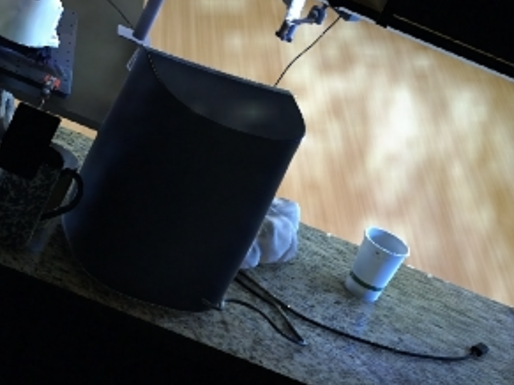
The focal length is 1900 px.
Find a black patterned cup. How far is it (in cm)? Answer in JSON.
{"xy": [16, 218], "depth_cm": 297.1}
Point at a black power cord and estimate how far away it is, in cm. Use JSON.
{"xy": [481, 350], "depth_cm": 333.8}
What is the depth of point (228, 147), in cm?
289.5
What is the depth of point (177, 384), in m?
3.015
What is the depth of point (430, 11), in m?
2.775
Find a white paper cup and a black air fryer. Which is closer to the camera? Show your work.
White paper cup: at (373, 248), depth ≈ 332.8 cm
Black air fryer: at (179, 244), depth ≈ 295.3 cm
Compare the depths: 295.3 < 332.8
Closer: black air fryer
